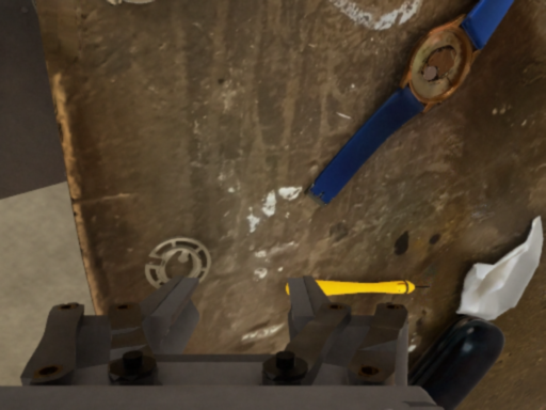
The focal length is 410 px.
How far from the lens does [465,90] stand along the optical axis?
23.3 centimetres

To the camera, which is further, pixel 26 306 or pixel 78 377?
pixel 26 306

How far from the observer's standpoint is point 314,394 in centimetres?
7.6

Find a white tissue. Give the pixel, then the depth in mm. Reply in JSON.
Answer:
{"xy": [486, 281], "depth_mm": 327}

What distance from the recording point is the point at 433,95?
222 mm

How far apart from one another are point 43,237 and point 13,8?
78.8 centimetres

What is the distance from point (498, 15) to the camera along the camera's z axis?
207 mm

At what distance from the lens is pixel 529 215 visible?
310 millimetres

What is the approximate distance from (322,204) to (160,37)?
12.0 centimetres

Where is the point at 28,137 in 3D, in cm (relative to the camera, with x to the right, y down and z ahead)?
(-42.1, -11.7, 70.1)

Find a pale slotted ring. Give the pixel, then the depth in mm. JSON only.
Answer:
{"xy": [198, 268], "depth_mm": 222}

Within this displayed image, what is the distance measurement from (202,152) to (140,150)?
0.028 m

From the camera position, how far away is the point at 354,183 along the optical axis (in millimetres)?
237

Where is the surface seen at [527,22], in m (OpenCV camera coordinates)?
(0.141, -0.101, 0.226)

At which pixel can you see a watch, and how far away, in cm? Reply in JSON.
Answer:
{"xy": [453, 44], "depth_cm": 21.1}

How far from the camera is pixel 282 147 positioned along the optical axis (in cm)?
21.0

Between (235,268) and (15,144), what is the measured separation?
642 millimetres

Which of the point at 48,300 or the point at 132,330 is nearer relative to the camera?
the point at 132,330

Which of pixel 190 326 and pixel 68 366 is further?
pixel 190 326

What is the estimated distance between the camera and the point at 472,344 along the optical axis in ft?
1.030

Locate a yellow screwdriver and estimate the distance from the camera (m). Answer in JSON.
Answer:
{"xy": [327, 285], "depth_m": 0.257}
